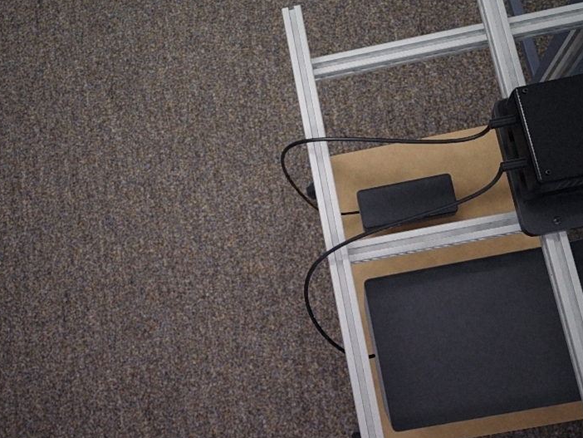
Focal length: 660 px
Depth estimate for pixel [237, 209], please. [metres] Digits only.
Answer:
1.19
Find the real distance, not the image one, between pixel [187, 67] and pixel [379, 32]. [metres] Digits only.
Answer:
0.37
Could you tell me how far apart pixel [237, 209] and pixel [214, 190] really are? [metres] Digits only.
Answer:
0.06
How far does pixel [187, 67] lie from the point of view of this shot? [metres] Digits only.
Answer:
1.26
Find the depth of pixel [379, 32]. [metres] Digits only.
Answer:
1.24
